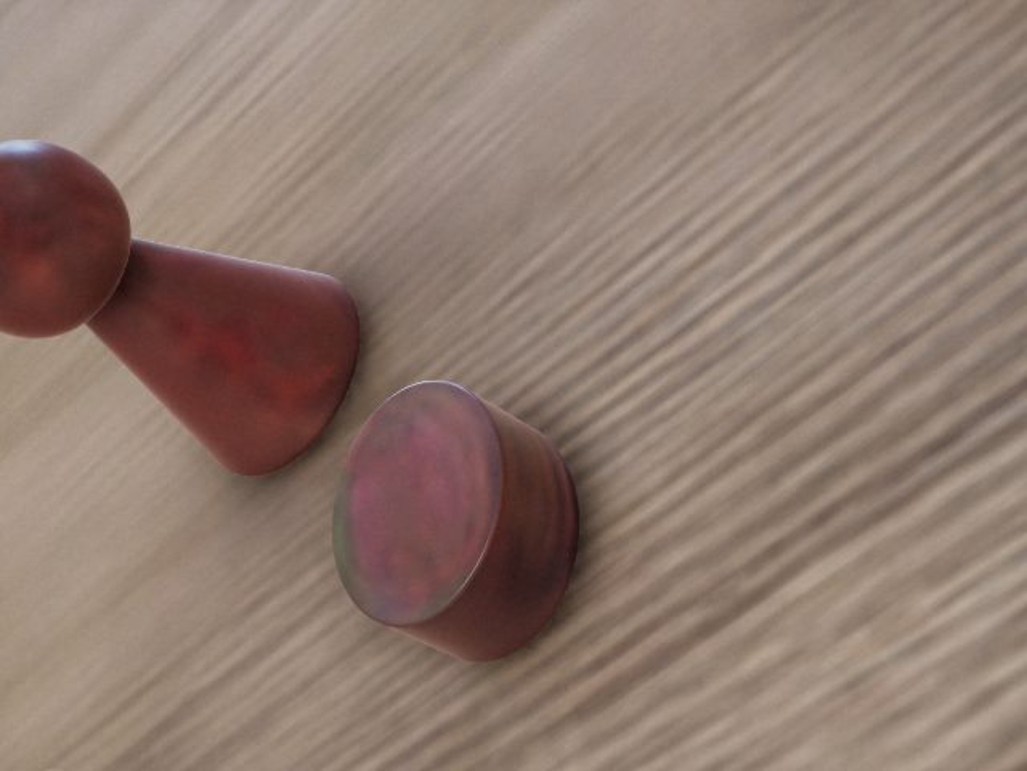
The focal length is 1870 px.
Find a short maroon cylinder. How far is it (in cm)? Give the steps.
Position in the image: (482, 572)
Endpoints: (406, 635), (505, 413)
Size in pixels = sqrt((505 - 406)**2 + (635 - 413)**2) = 243 px
True size ~ 3.5 cm
Depth = focal length * true size / size in pixels = 1870 * 3.5 / 243 = 26.9 cm
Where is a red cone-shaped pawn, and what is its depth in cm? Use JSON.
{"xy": [283, 357], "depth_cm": 31.6}
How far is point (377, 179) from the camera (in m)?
0.341
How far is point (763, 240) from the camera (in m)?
0.270
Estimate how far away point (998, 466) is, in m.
0.228
